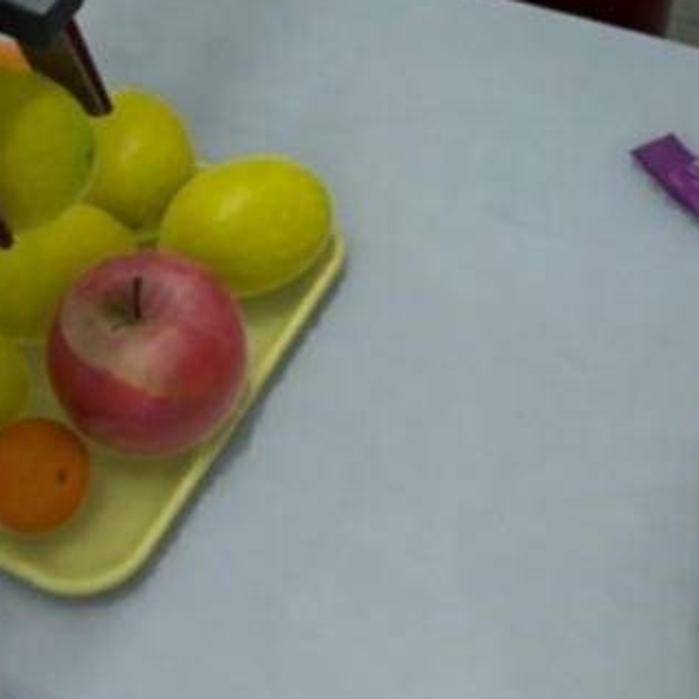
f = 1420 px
1. Please tell me the depth of the red apple at (161, 375) as seen from the camera.
(A) 53.3 cm
(B) 80.2 cm
(C) 35.5 cm
(D) 120.6 cm
A
2. Work out which of the surface at (106, 404) and the surface at (40, 58) is closer to the camera.
(A) the surface at (106, 404)
(B) the surface at (40, 58)
B
3. How far is the small orange fruit at (49, 476) from me, looking through this camera?
(A) 29.5 cm
(B) 53.4 cm
B
4. how far is it the surface at (40, 58) to the small orange fruit at (49, 476)
(A) 16.3 cm
(B) 24.1 cm
A
5. Tell me the distance from the viewpoint to the surface at (253, 204).
(A) 59.4 cm
(B) 90.9 cm
(C) 38.8 cm
A
6. How far back from the lens is the surface at (5, 334)?
(A) 35.7 cm
(B) 21.6 cm
(C) 13.1 cm
(D) 59.0 cm
D
7. So how far away from us is the surface at (167, 274) in this picture?
(A) 81.7 cm
(B) 55.4 cm
B
